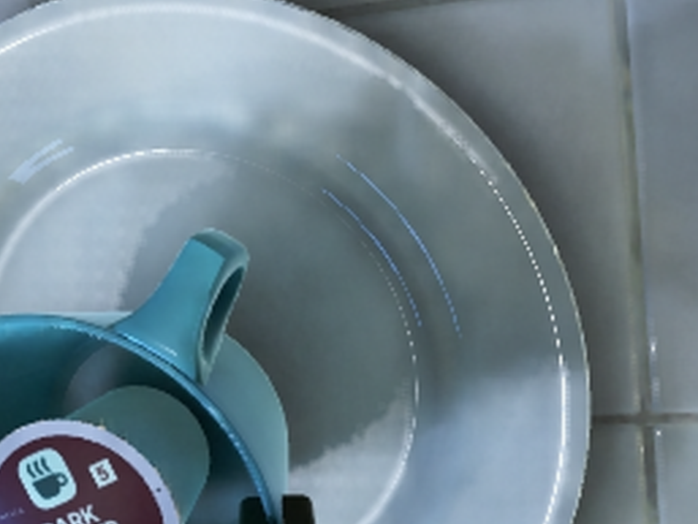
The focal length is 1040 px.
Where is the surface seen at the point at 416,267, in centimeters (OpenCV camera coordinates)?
(1.6, 0.1, 25.9)

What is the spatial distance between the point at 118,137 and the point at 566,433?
5.32 inches

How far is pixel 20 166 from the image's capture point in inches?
10.67

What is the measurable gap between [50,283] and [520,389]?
0.430 feet

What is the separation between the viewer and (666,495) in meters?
0.28

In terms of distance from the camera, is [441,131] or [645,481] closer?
[441,131]

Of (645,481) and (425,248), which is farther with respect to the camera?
(645,481)

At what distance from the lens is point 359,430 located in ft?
0.91

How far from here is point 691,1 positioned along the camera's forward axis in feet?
0.81

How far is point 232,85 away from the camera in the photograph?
25.2 centimetres

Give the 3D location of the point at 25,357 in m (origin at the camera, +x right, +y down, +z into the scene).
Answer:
(-0.078, 0.023, 0.243)

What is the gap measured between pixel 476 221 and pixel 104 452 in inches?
3.93

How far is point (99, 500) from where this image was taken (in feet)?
0.72

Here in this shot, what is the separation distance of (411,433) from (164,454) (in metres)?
0.07

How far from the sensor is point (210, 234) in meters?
0.19

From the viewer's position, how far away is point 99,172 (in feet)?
0.90

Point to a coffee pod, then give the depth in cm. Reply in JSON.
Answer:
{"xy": [88, 481], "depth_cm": 21.9}
